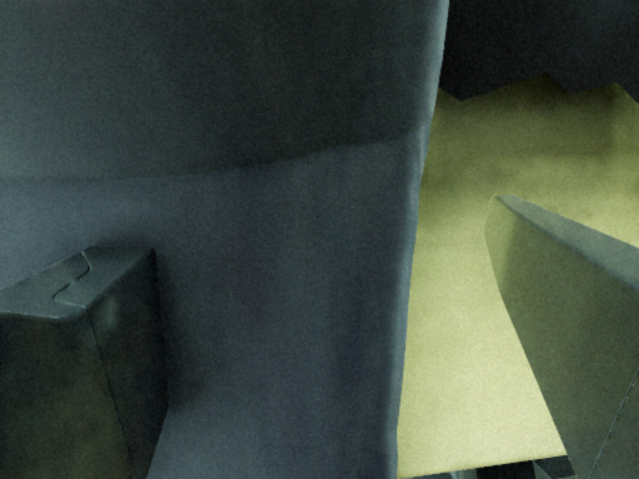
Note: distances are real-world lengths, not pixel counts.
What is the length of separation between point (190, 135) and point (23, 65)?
0.068ft

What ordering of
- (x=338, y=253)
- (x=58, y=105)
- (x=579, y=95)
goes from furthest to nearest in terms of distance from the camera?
(x=579, y=95) > (x=338, y=253) > (x=58, y=105)

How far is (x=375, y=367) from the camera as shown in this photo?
3.94 inches

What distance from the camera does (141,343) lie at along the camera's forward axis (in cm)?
7.7

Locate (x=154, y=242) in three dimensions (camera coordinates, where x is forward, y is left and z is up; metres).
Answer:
(0.079, 0.025, 0.000)

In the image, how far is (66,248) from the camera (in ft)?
0.262

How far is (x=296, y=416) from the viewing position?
0.302ft

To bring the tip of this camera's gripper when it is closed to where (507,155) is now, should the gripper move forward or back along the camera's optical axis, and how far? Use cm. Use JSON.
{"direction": "forward", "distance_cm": 4.0}

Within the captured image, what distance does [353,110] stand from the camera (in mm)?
74

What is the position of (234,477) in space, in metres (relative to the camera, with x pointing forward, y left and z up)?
(0.094, 0.016, -0.043)

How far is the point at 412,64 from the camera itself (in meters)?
0.077

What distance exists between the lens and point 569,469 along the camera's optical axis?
0.762m

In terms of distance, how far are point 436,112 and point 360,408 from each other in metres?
0.091

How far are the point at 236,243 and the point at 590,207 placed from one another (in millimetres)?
120

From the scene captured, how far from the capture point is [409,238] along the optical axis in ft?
0.321

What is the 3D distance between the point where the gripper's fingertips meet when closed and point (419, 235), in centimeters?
4.6

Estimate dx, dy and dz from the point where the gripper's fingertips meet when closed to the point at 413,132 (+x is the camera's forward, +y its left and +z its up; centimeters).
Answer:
(-2.3, -1.0, 1.4)

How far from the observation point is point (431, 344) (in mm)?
154

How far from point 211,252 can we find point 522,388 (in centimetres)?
11.6

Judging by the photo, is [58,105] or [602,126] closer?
[58,105]

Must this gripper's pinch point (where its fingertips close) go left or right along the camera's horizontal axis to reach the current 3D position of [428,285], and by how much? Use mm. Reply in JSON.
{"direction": "right", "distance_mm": 26}

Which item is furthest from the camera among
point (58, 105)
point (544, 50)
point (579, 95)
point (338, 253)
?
point (579, 95)

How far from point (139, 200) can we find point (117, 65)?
22 mm

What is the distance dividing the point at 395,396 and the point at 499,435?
0.204 feet

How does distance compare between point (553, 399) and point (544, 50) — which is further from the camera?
point (544, 50)

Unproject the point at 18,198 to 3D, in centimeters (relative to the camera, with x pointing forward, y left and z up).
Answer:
(7.8, 4.6, 0.6)
